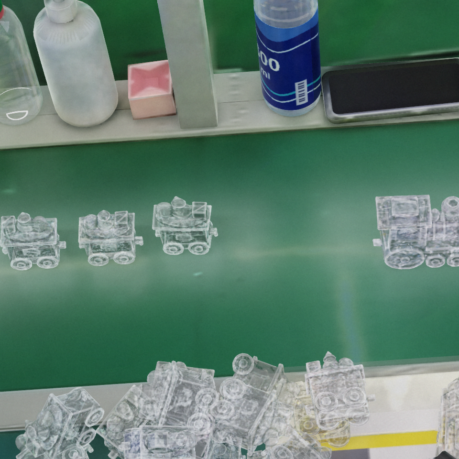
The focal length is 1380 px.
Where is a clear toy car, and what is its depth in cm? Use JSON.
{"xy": [102, 243], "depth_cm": 138.3}
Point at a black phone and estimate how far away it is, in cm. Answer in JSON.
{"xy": [375, 86], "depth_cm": 151.6}
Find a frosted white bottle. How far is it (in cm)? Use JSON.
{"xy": [91, 79], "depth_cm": 144.7}
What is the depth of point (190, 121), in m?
1.50
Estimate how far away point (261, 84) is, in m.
1.50
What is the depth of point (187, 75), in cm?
143.3
